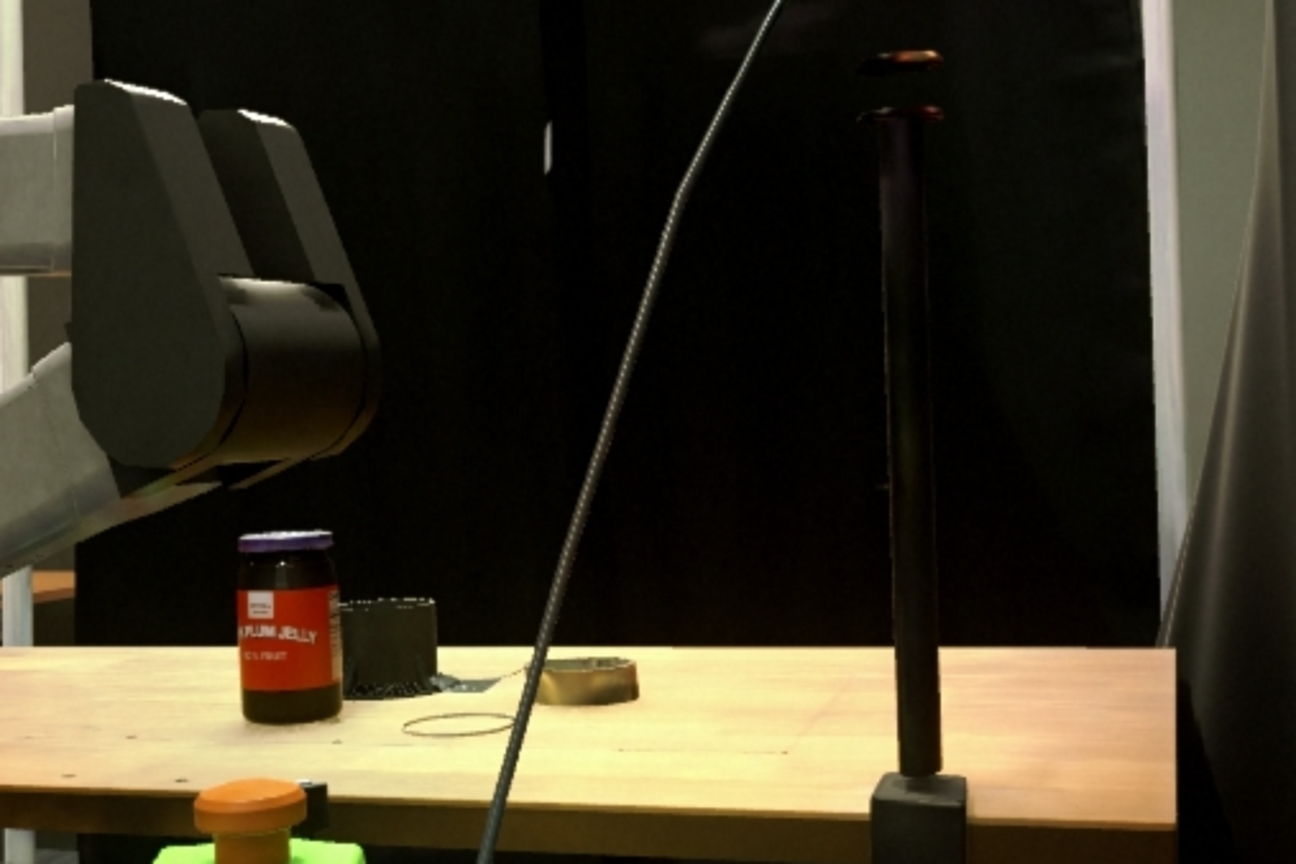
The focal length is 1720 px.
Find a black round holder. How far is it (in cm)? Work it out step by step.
Pixel: (384, 660)
Endpoints: (416, 601), (422, 695)
Apparent size = sqrt((422 - 416)**2 + (695 - 601)**2) = 94 px
True size ~ 7.1 cm
Depth = focal length * true size / apparent size = 1720 * 7.1 / 94 = 129.9 cm
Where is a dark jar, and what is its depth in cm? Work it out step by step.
Pixel: (302, 676)
Endpoints: (285, 552), (293, 725)
Apparent size = sqrt((293 - 285)**2 + (725 - 552)**2) = 173 px
True size ~ 12.0 cm
Depth = focal length * true size / apparent size = 1720 * 12.0 / 173 = 119.3 cm
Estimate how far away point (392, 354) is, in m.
1.868
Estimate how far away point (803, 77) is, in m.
1.724
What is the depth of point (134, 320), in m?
0.542
